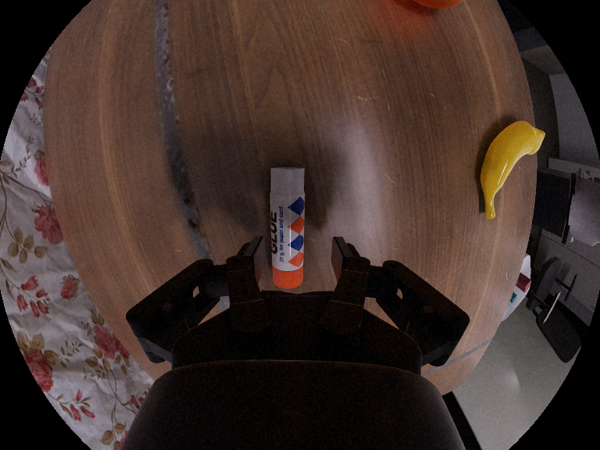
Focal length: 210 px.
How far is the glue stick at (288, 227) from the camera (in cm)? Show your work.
Real span ≈ 2.5 cm
Edge pixels: (271, 227), (303, 227)
Span in the image = 303 - 271 = 32 px
Depth = focal length × real span / span in the image = 210 × 2.5 / 32 = 16.4 cm
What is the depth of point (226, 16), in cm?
11.8
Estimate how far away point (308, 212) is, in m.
0.179
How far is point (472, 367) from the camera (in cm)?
31.2
